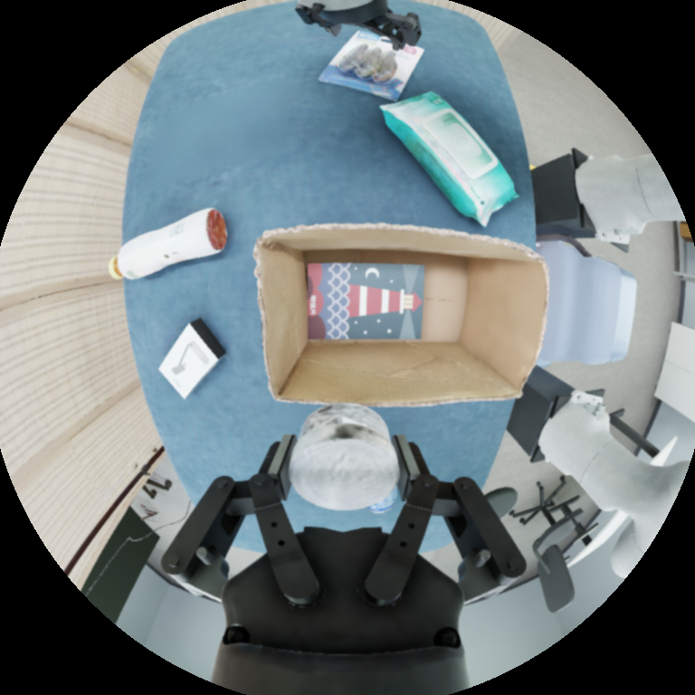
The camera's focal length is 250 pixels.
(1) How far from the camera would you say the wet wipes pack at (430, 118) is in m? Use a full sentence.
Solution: The depth of the wet wipes pack at (430, 118) is 0.203 m.
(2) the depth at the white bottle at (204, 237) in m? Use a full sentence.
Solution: In this image, the depth of the white bottle at (204, 237) is roughly 0.240 m.
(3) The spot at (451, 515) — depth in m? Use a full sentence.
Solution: The depth at the spot at (451, 515) is 0.097 m.
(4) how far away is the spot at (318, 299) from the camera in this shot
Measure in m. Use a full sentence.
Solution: The spot at (318, 299) sits 0.299 m from the camera.
